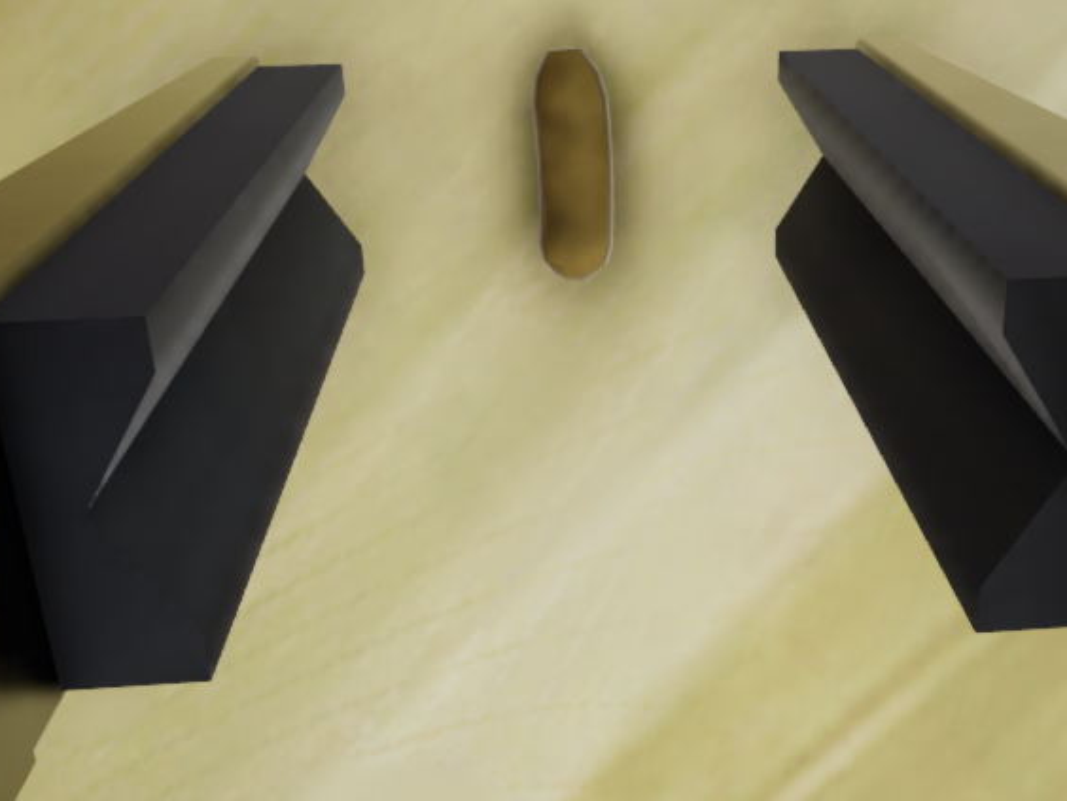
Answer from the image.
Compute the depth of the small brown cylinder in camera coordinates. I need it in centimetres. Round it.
15
